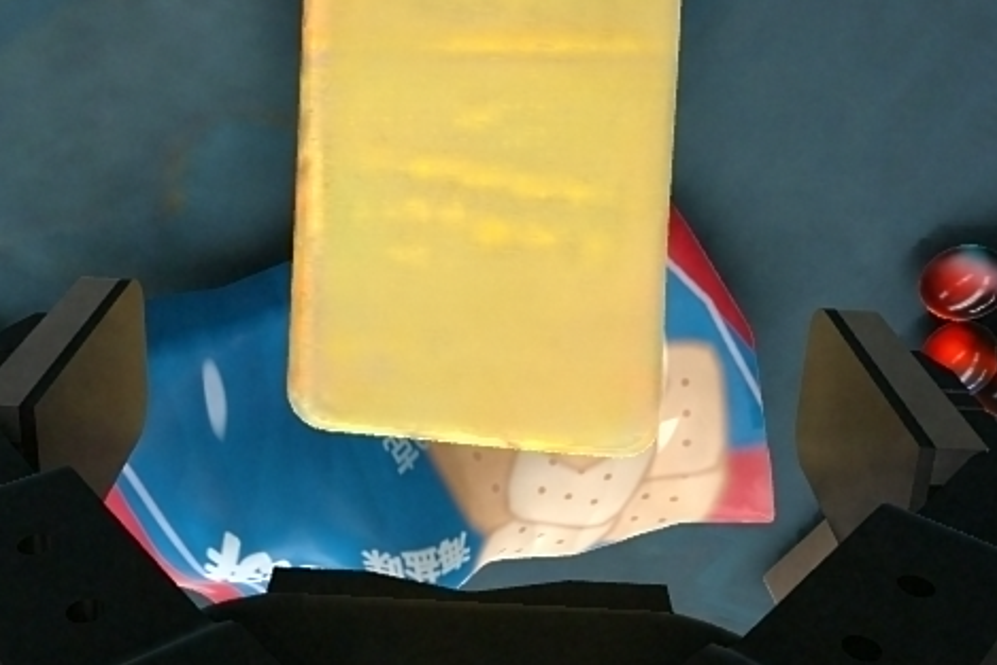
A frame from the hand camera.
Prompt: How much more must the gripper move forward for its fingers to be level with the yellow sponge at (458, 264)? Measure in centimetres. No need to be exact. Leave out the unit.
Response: 6

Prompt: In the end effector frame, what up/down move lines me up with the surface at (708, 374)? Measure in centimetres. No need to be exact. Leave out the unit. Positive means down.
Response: +6

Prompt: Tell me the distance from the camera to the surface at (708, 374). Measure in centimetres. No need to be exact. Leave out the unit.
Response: 28

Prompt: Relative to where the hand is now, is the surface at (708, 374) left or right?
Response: right

